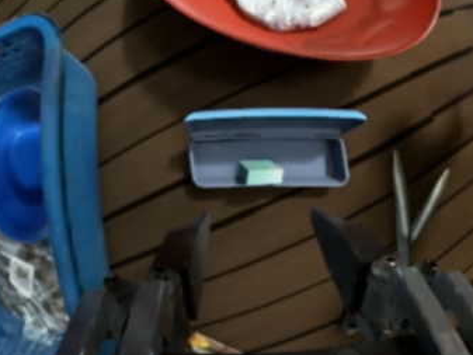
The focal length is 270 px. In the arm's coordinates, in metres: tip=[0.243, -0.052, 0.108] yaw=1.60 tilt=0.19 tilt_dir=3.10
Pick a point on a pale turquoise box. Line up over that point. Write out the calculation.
Pale turquoise box: at (253, 174)
Where the gripper would land: (248, 185)
Error right in the image ≈ 0.004 m
Error up in the image ≈ 0.011 m
Image right, in the arm's axes = (cos(yaw), sin(yaw)) = (cos(1.60), sin(1.60)) = (-0.029, 1.000)
Image up, in the arm's axes = (-sin(yaw), cos(yaw)) = (-1.000, -0.029)
Move = error right × image right + error up × image up = 0.004 × (-0.029, 1.000) + 0.011 × (-1.000, -0.029) = (-0.011, 0.004) m
Goal = tip + move = (0.243, -0.052) + (-0.011, 0.004) = (0.232, -0.048) m
Length of the move = √((-0.011)² + 0.004²) = 0.012 m
Lined up already (within 0.02 m)? 0.012 < 0.02, so yes
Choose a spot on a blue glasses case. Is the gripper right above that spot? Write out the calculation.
Blue glasses case: at (308, 162)
Where the gripper would land: (248, 185)
Error right in the image ≈ 0.066 m
Error up in the image ≈ 0.020 m
Image right, in the arm's axes = (cos(yaw), sin(yaw)) = (cos(1.60), sin(1.60)) = (-0.029, 1.000)
Image up, in the arm's axes = (-sin(yaw), cos(yaw)) = (-1.000, -0.029)
Move = error right × image right + error up × image up = 0.066 × (-0.029, 1.000) + 0.020 × (-1.000, -0.029) = (-0.022, 0.065) m
Goal = tip + move = (0.243, -0.052) + (-0.022, 0.065) = (0.221, 0.013) m
Length of the move = √((-0.022)² + 0.065²) = 0.069 m
Lined up (within 0.02 m)? 0.069 ≥ 0.02, so no
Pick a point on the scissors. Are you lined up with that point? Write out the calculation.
Scissors: at (402, 197)
Where the gripper would land: (248, 185)
Error right in the image ≈ 0.186 m
Error up in the image ≈ -0.019 m
Image right, in the arm's axes = (cos(yaw), sin(yaw)) = (cos(1.60), sin(1.60)) = (-0.029, 1.000)
Image up, in the arm's axes = (-sin(yaw), cos(yaw)) = (-1.000, -0.029)
Move = error right × image right + error up × image up = 0.186 × (-0.029, 1.000) + (-0.019) × (-1.000, -0.029) = (0.014, 0.187) m
Goal = tip + move = (0.243, -0.052) + (0.014, 0.187) = (0.257, 0.135) m
Length of the move = √(0.014² + 0.187²) = 0.188 m
Lined up (within 0.02 m)? 0.188 ≥ 0.02, so no
